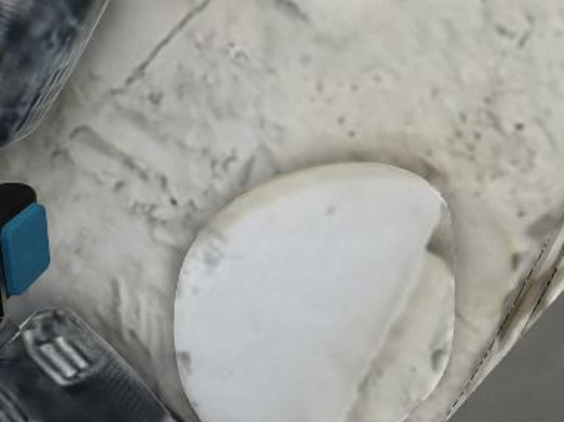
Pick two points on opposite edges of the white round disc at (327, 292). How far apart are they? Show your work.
True size ≈ 12.5 cm
Edge pixels: (176, 292), (454, 292)
Size in pixels = 454 - 176 = 278 px
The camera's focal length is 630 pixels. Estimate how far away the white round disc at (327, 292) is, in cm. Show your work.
Distance from the camera = focal length * true size / size in pixels = 630 * 12.5 / 278 = 28.3 cm
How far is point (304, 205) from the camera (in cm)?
26.9
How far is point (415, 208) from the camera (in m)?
0.266
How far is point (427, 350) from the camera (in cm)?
28.7
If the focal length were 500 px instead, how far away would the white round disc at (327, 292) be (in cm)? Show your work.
Distance from the camera = focal length * true size / size in pixels = 500 * 12.5 / 278 = 22.5 cm
